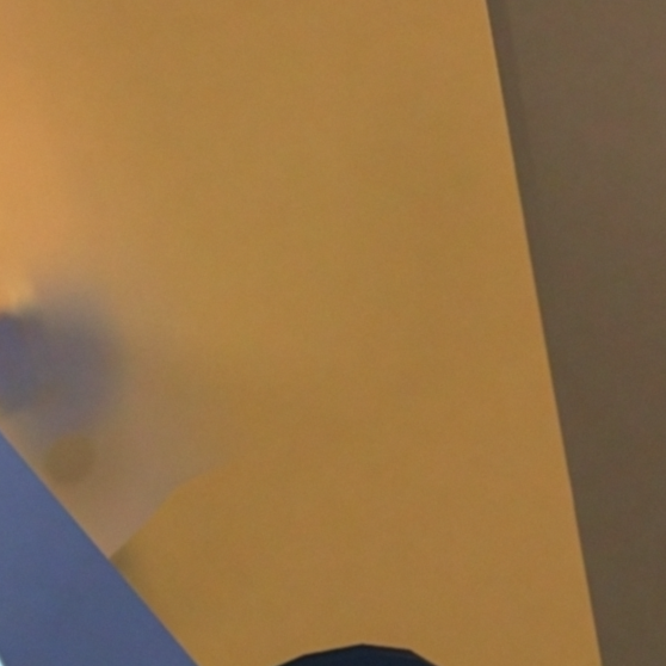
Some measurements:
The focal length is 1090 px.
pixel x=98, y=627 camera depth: 0.159 meters.
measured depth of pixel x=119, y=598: 0.163 meters.
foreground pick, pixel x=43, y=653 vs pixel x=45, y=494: Pixel x=43, y=653.
